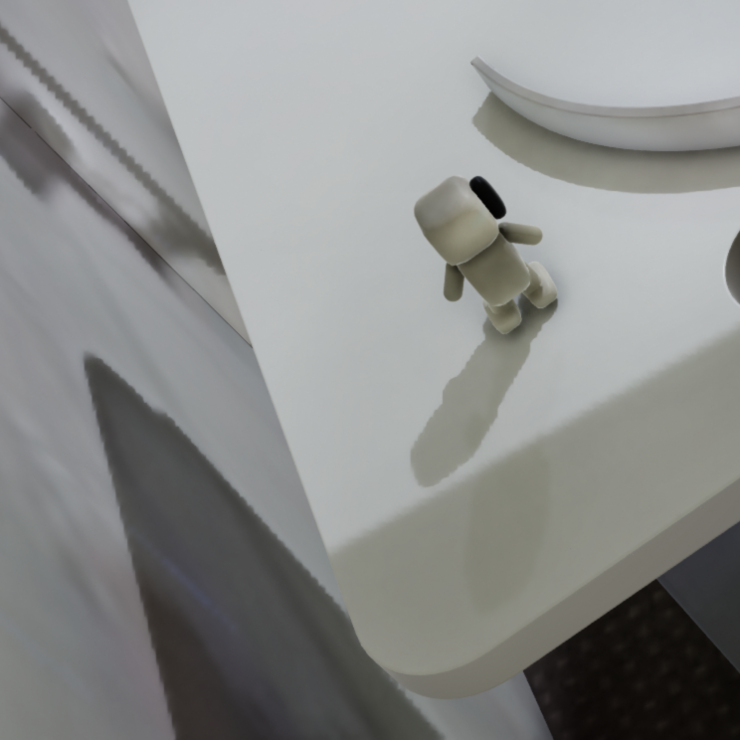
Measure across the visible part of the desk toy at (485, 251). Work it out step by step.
True size ≈ 4.2 cm
Opposite edges: (445, 267), (542, 231)
Apparent size = √((542 - 445)² + (267 - 231)²) = 103 px
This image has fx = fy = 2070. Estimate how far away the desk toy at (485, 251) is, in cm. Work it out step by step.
Distance = focal length × true size / apparent size = 2070 × 4.2 / 103 = 84.4 cm
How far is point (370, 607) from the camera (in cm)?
79.0
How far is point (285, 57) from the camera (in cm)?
107.7
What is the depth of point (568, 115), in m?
0.881
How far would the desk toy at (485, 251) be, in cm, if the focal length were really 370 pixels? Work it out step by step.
Distance = focal length × true size / apparent size = 370 × 4.2 / 103 = 15.1 cm
